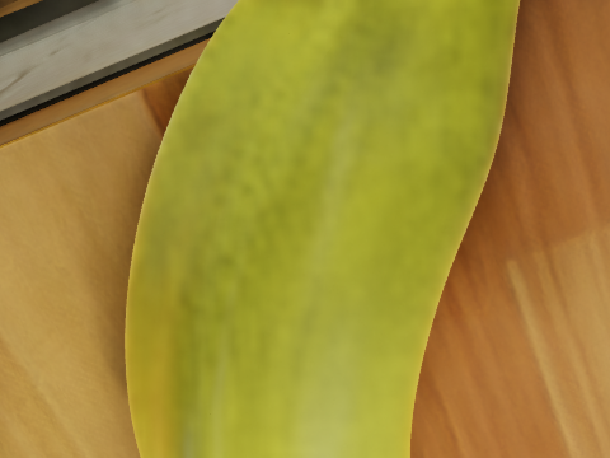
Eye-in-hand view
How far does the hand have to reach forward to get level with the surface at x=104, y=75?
2.5 cm
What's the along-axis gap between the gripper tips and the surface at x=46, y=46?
7.4 cm
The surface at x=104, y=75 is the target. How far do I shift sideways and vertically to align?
left: 2.8 cm; up: 2.4 cm
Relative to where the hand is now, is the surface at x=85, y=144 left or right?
left
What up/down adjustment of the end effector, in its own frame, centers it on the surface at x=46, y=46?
up: 2.1 cm
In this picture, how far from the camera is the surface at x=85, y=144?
9.0 cm
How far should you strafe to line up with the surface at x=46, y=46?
left: 5.0 cm
